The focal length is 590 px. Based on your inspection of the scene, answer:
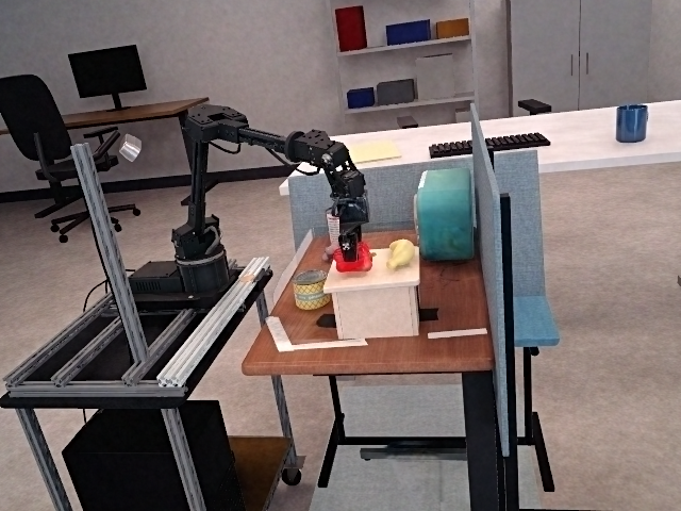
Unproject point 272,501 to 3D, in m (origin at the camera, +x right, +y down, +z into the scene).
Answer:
(-0.179, 0.652, 1.558)

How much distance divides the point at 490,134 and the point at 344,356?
53.58 inches

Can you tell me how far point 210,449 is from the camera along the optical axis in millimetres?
1140

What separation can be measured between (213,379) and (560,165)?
1.39 m

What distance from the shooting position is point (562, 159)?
1.62 m

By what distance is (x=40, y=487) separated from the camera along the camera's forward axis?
173.7cm

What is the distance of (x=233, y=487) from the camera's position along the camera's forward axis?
4.049 feet

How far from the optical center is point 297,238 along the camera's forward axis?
1514mm

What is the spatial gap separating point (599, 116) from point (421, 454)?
1331 millimetres

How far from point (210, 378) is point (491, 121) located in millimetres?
1437

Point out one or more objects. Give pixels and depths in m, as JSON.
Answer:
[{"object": "mug", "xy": [630, 132], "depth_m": 1.664}, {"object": "computer keyboard", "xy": [522, 142], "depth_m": 1.790}, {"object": "yellow banana", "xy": [403, 252], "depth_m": 0.950}, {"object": "red bell pepper", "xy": [353, 266], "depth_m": 0.939}, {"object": "tin can", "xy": [306, 282], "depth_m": 1.083}, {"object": "teal toy microwave", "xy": [441, 232], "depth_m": 1.175}]

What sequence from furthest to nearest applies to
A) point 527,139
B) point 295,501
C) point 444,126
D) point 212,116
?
point 444,126 > point 527,139 > point 295,501 > point 212,116

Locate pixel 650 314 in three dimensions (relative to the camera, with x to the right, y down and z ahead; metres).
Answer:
(1.148, 0.219, 2.178)

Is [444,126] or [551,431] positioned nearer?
[551,431]

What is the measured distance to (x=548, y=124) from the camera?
6.823 feet

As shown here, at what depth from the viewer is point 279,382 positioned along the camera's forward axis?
147.5 centimetres

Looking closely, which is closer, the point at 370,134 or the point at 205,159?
the point at 205,159

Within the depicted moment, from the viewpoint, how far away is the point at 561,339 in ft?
6.91
